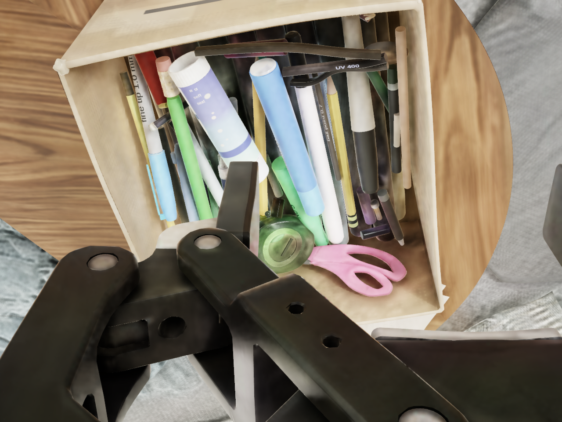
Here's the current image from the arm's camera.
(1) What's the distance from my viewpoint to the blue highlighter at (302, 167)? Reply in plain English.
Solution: Relative to the camera, the blue highlighter at (302, 167) sits at a depth of 42.8 centimetres.
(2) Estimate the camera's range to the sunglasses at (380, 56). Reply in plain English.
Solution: Measured from the camera, the sunglasses at (380, 56) are 35.8 centimetres away.
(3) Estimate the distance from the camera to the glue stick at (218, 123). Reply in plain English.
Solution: The glue stick at (218, 123) lies at roughly 40.0 centimetres from the camera.
